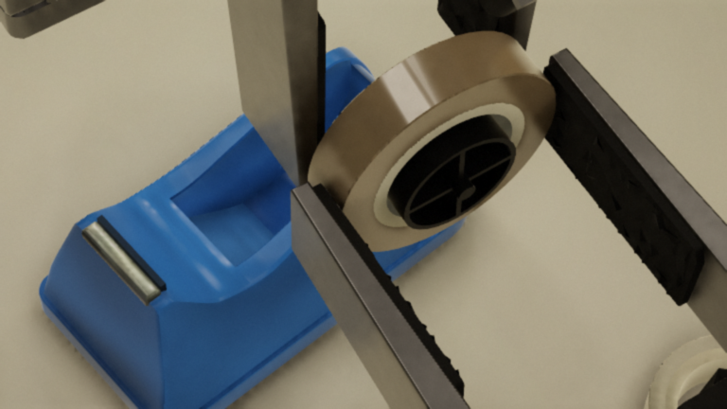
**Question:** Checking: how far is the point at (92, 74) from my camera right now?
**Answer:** About 56.3 cm.

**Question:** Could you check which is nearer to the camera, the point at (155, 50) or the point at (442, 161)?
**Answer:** The point at (442, 161).

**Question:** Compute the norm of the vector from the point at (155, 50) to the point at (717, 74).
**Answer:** About 15.3 cm.

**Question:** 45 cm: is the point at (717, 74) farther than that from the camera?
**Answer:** Yes.

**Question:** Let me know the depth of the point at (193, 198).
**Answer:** About 51.2 cm.

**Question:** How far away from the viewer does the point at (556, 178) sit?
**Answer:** About 54.9 cm.

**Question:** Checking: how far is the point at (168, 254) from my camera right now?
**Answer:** About 49.3 cm.

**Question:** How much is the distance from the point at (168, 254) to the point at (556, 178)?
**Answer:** About 11.3 cm.

